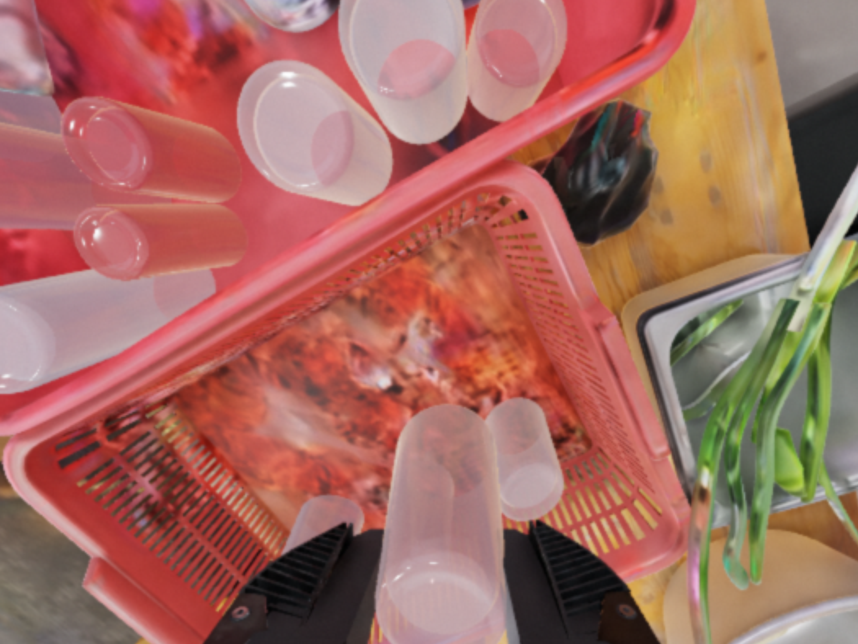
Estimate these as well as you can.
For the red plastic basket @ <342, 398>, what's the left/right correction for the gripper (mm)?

left: 100 mm

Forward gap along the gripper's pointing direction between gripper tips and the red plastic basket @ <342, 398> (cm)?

17 cm

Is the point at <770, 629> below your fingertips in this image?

yes

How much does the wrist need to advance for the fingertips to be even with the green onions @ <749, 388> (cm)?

7 cm

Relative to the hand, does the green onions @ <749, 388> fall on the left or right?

right

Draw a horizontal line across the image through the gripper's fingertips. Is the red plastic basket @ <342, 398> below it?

no

